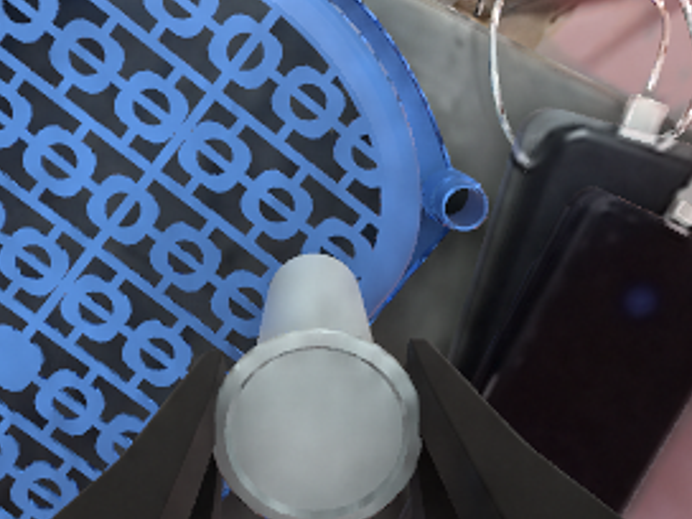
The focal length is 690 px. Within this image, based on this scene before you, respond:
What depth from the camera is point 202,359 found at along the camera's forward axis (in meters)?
0.107

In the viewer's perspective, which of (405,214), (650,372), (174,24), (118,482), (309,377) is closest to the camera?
(118,482)

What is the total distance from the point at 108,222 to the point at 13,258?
0.109 feet

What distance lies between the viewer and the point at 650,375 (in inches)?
11.08

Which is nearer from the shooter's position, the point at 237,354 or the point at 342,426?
the point at 342,426

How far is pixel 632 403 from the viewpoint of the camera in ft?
0.931

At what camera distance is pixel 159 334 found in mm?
229

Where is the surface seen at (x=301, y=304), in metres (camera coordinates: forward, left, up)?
(0.126, 0.008, -0.008)

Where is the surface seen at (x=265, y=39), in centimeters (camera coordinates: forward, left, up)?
(20.8, 2.5, 6.9)

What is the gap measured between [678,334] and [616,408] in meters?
0.037

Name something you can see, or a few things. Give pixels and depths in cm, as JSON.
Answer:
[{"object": "blue plastic tray", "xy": [347, 31], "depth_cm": 21.2}, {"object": "white plastic cylinder", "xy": [311, 441], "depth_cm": 10.4}, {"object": "black power bank", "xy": [591, 146], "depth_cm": 26.7}]

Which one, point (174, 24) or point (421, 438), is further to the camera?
point (174, 24)

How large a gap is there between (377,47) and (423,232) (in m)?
0.077

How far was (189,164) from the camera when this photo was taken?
0.709ft

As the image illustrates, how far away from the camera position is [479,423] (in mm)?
84

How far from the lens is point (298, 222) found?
22.3 cm

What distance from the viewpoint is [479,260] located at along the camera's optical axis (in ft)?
0.934

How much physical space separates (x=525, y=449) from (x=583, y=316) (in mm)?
208
